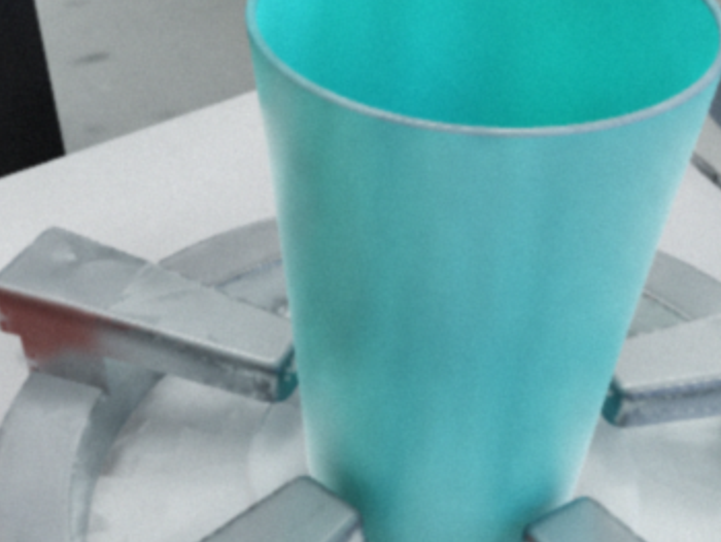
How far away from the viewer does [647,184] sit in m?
0.103

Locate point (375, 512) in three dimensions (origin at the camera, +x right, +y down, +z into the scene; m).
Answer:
(0.002, 0.030, 0.136)

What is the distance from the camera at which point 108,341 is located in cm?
16.0

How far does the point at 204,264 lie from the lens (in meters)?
0.191

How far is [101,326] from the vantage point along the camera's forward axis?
15.9cm

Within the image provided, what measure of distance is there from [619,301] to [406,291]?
24mm

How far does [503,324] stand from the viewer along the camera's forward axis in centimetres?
11.0

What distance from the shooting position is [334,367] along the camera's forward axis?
0.405 feet

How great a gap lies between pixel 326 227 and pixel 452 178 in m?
0.017

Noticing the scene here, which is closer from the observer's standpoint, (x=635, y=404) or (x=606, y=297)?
(x=606, y=297)

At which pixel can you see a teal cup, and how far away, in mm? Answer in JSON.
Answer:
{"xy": [429, 167], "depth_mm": 97}

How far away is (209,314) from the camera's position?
0.160m

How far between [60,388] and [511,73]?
0.082 m

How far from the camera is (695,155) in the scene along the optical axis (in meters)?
0.240

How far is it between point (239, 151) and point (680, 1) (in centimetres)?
13.8

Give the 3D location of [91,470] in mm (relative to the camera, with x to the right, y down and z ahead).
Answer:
(-40, 30, 162)
